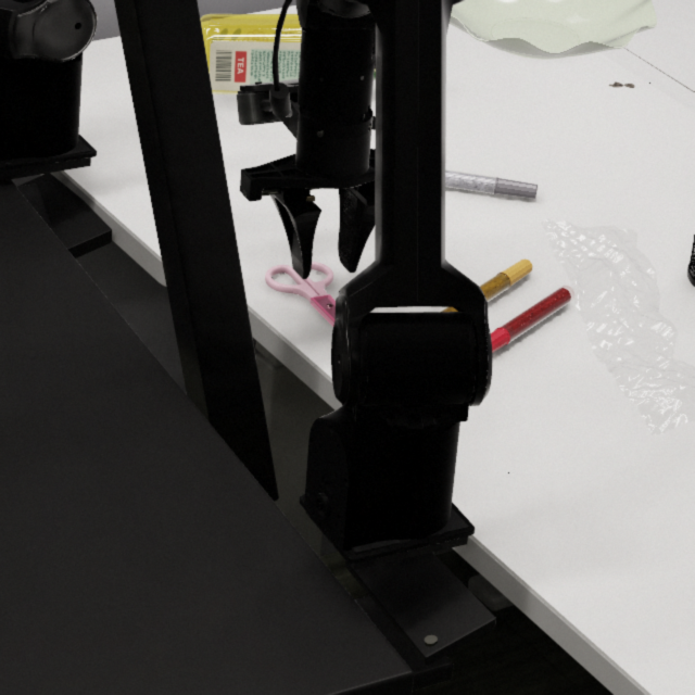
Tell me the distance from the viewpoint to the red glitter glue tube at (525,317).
7 feet, roughly.
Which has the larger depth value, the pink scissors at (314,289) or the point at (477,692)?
That's the point at (477,692).
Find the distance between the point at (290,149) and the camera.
Approximately 8 feet.
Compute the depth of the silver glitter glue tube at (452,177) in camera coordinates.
The camera is 8 feet from the silver glitter glue tube at (452,177).
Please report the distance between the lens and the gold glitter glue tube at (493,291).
7 feet from the camera.
